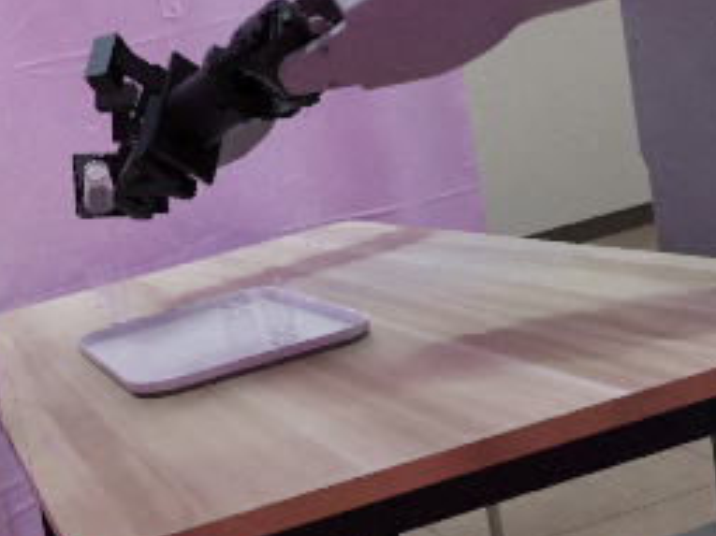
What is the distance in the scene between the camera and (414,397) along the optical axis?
830mm

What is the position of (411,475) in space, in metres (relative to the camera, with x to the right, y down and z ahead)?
(0.030, 0.123, 0.705)

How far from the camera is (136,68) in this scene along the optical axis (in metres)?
0.95

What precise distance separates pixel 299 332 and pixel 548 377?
31.9 cm

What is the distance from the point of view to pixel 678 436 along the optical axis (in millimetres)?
850

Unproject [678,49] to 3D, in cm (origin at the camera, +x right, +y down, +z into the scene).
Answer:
(31.4, -21.9, 131.9)

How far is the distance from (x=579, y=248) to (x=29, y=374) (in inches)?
22.06

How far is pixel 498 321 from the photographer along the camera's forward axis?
3.278 ft

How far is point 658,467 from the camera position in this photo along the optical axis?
2603mm

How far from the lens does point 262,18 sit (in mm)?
899

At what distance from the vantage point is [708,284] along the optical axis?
0.99 m

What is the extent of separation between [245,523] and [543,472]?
9.25 inches

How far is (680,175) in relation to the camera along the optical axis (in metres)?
1.36

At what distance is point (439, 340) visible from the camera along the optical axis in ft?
3.19

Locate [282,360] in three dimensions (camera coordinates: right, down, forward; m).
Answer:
(-0.064, 0.078, 0.985)
